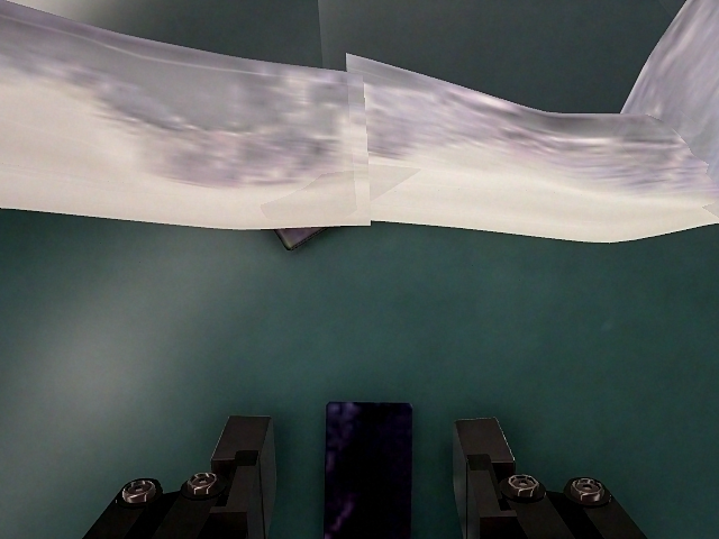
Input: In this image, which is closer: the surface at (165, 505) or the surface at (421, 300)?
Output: That would be the surface at (165, 505).
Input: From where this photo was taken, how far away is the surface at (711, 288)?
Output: I'd estimate 163 mm.
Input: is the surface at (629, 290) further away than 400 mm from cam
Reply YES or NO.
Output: NO
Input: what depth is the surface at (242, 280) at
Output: Somewhere near 164 mm.
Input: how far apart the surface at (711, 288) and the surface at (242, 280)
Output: I get 98 mm.
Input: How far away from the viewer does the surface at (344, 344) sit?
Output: About 163 mm.
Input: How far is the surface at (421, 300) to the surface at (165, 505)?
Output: approx 66 mm
